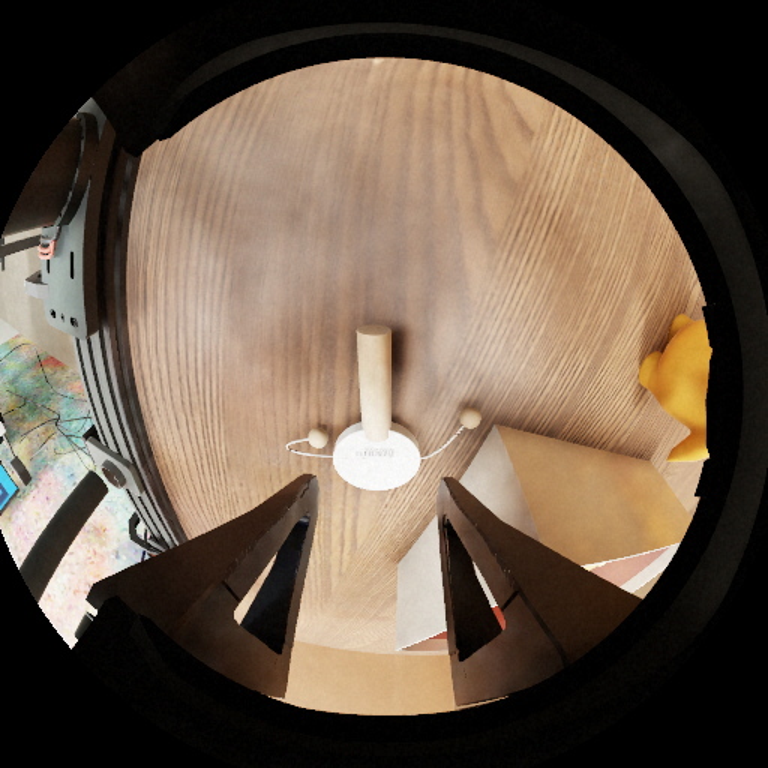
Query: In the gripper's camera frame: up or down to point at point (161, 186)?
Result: Up
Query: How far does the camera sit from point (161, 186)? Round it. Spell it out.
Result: Nine centimetres
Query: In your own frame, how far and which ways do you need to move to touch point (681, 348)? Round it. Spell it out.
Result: Sixteen centimetres to the right; six centimetres up; two centimetres forward
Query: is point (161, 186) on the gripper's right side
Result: No
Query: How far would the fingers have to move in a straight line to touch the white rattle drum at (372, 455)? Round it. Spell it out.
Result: Six centimetres
